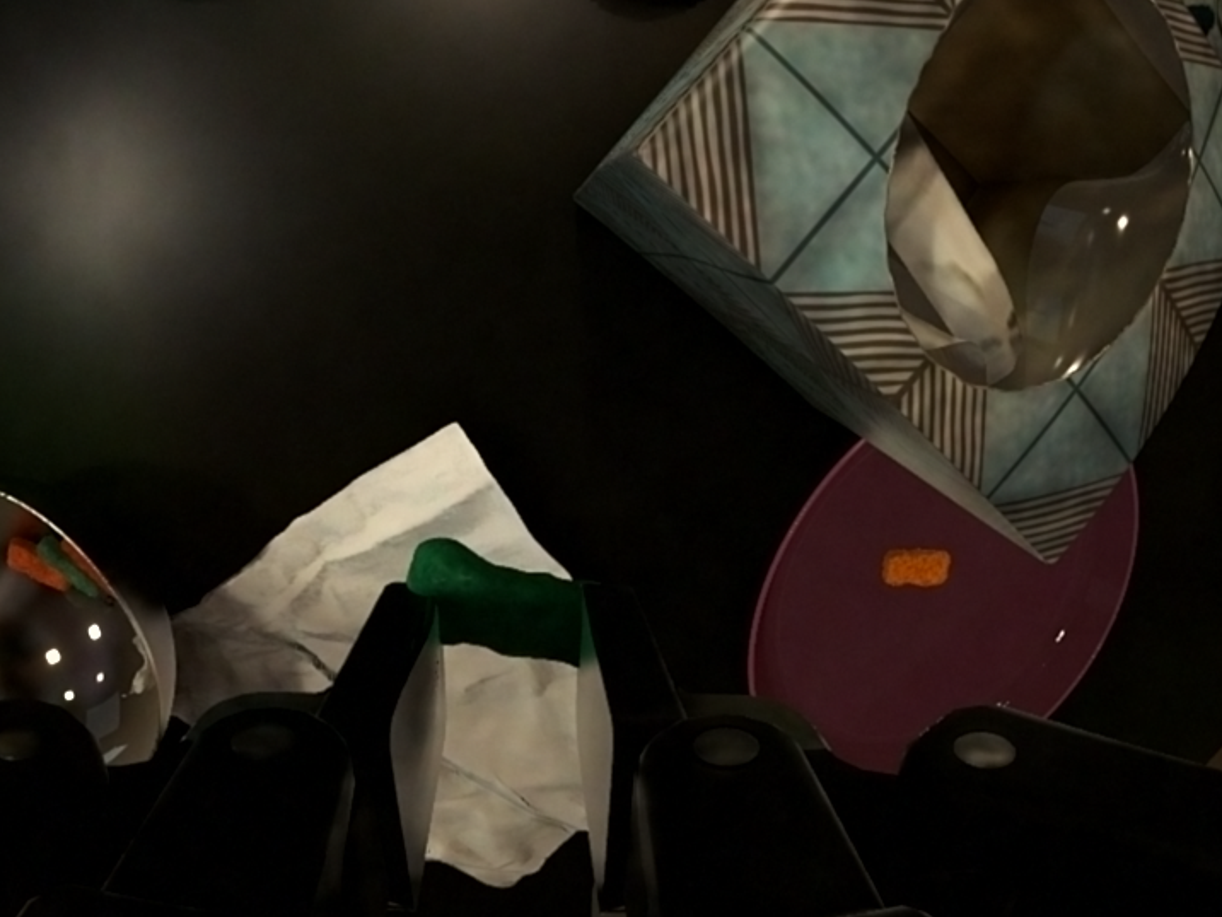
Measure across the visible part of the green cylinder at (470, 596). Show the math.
True size ≈ 2.2 cm
Endpoints: (406, 581), (581, 624)
Size in pixels = √((581 − 406)² + (624 − 581)²) = 180 px
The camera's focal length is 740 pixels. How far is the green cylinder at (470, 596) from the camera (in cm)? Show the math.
Distance from the camera = focal length × true size ÷ size in pixels = 740 × 2.2 ÷ 180 = 9.0 cm
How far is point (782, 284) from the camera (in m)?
0.104
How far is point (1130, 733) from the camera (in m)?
0.277
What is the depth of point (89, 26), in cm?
21.7
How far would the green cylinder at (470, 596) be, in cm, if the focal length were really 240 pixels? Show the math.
Distance from the camera = focal length × true size ÷ size in pixels = 240 × 2.2 ÷ 180 = 2.9 cm
